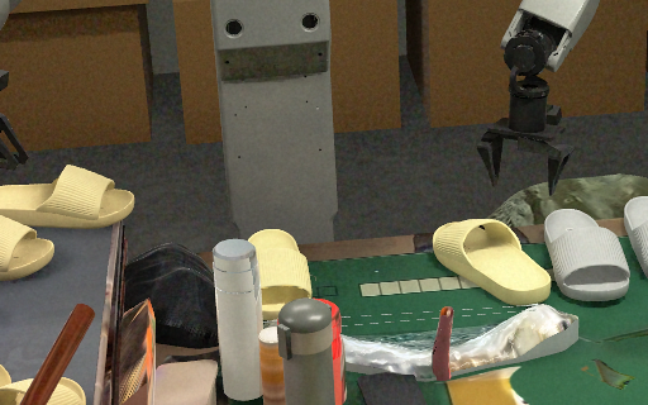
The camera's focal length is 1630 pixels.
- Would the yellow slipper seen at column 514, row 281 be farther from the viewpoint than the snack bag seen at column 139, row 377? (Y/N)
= Y
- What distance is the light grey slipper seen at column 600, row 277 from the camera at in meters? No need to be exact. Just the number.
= 2.5
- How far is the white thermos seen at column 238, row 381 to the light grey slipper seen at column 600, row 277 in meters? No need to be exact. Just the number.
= 0.6
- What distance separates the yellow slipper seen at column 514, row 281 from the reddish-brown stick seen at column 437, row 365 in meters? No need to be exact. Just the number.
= 0.3
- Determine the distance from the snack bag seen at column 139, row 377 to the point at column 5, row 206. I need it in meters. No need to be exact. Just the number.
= 0.6
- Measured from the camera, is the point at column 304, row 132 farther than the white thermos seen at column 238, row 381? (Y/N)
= Y
